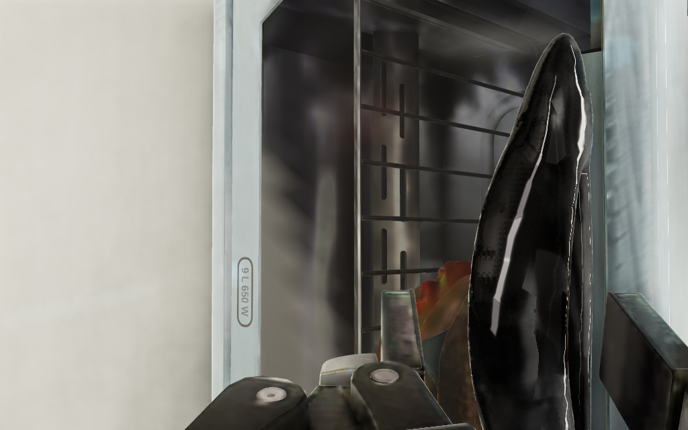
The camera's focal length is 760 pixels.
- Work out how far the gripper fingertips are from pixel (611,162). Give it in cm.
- About 5.2 cm.
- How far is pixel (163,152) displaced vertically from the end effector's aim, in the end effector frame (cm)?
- 0.6 cm up.
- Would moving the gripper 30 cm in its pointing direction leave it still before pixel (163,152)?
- Nope.
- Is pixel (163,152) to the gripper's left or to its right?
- Left.
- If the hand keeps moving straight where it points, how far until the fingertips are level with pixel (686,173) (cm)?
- About 3.0 cm.
